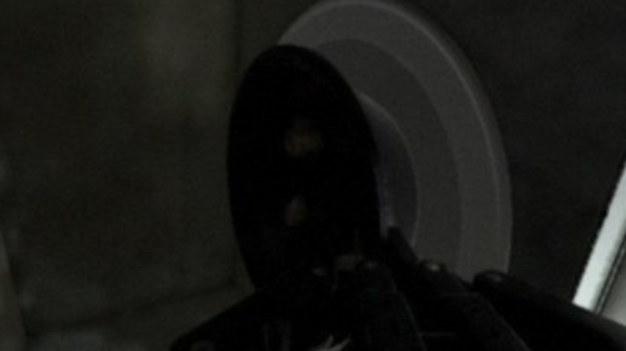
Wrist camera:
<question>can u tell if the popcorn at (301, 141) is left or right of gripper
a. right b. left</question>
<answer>b.</answer>
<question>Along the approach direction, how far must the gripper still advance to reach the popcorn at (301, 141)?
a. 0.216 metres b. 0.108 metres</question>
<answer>b.</answer>
